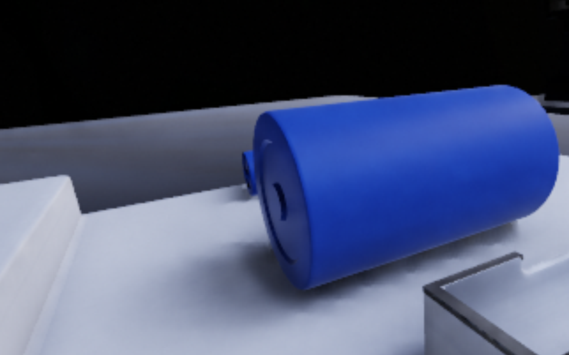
| line length pixel x=453, y=101 to the large blue cylinder at x=357, y=182 | 3.0 cm |
| line length pixel x=214, y=306 to pixel x=92, y=205 | 11.4 cm |
| line length pixel x=82, y=156 to pixel x=16, y=292 | 23.2 cm |
| line length pixel x=550, y=288 to pixel x=37, y=352 | 8.0 cm |
| pixel x=37, y=352 z-depth | 7.0 cm |
| foreground pick, pixel x=453, y=101 vs pixel x=92, y=205 | pixel x=453, y=101 |
| the large blue cylinder at x=357, y=182 distance to camera | 6.1 cm |
| pixel x=16, y=292 camera range | 7.2 cm |
